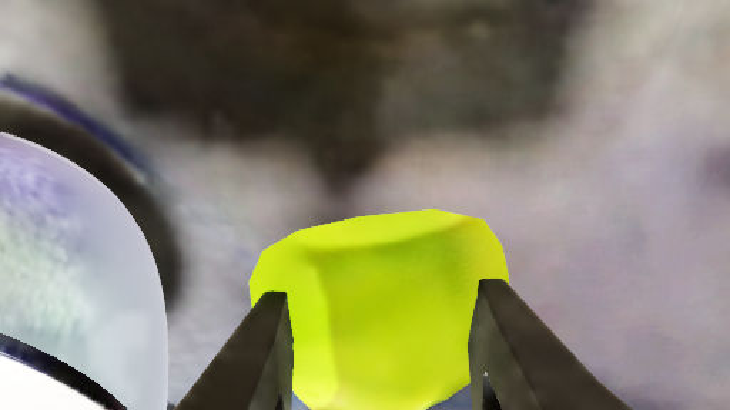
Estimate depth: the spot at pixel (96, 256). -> Depth: 5.9 inches.
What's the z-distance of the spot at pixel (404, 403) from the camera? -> Looks like 4.8 inches.
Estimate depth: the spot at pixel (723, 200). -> That's 7.1 inches.
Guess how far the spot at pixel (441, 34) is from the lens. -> About 5.8 inches from the camera.
